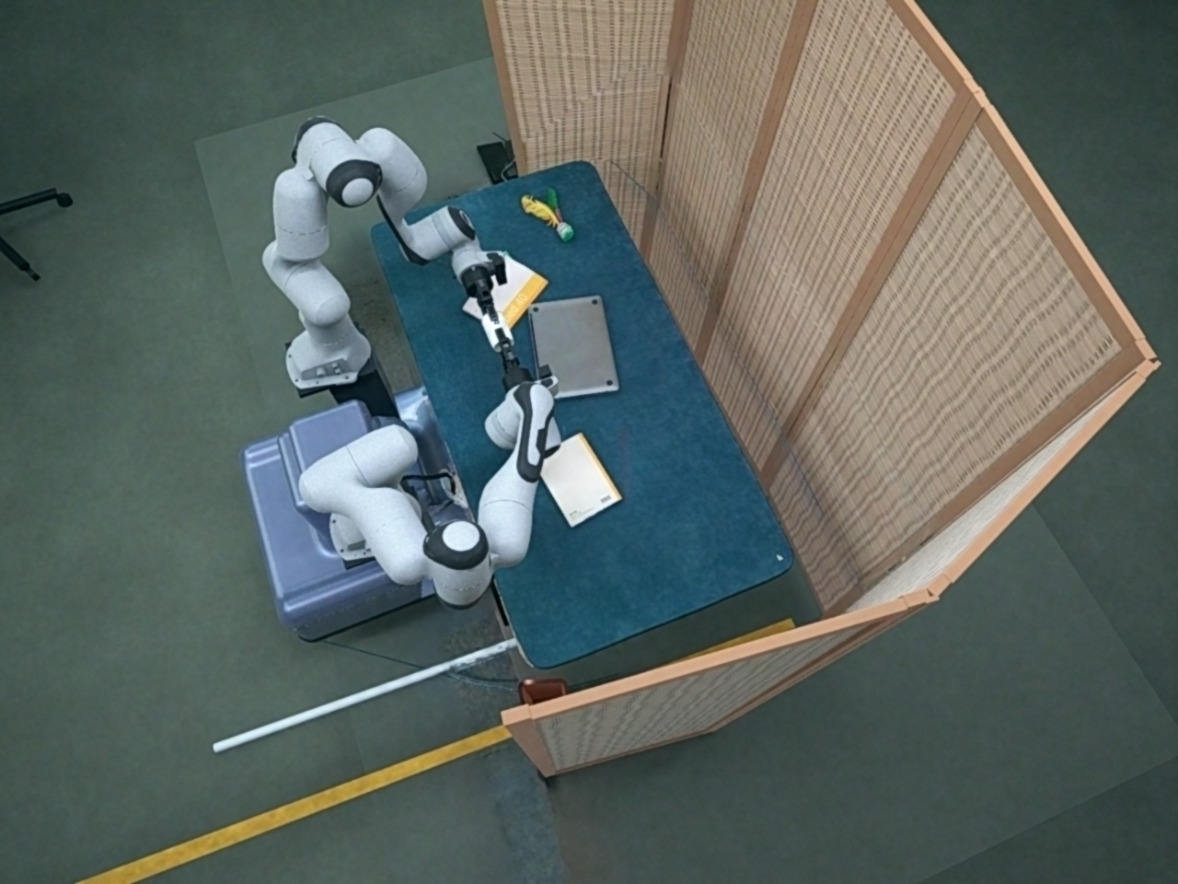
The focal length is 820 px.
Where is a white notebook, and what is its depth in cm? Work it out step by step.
Position in the image: (583, 483)
Endpoints: (552, 494), (600, 465)
Size in the image = √((600 − 552)² + (494 − 465)²) = 56 px
True size ≈ 14.5 cm
Distance = focal length × true size ÷ size in the image = 820 × 14.5 ÷ 56 = 212.3 cm
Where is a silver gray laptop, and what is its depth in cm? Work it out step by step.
Position in the image: (572, 321)
Endpoints: (533, 353), (610, 342)
Size in the image = √((610 − 533)² + (353 − 342)²) = 78 px
True size ≈ 21.0 cm
Distance = focal length × true size ÷ size in the image = 820 × 21.0 ÷ 78 = 220.8 cm
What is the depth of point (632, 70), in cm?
235.5
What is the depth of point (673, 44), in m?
2.27
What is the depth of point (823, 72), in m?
1.67
